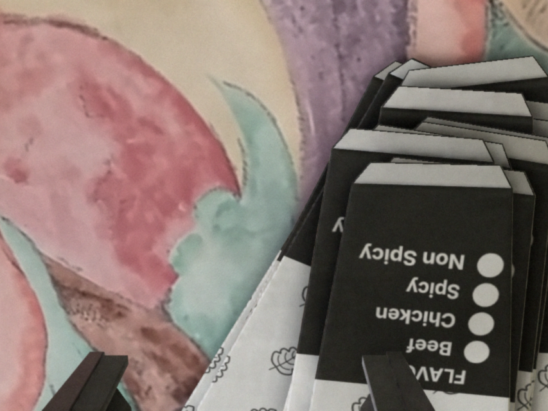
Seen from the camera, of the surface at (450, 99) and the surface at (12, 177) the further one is the surface at (12, 177).
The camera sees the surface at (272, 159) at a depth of 24.4cm.
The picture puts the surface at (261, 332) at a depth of 25.7cm.
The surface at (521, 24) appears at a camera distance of 22.2cm.
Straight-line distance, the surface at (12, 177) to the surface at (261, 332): 12.2cm.
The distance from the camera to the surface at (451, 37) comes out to 22.5cm.
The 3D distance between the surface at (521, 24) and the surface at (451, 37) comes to 2.5cm.
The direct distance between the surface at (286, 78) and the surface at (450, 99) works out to 6.1cm.
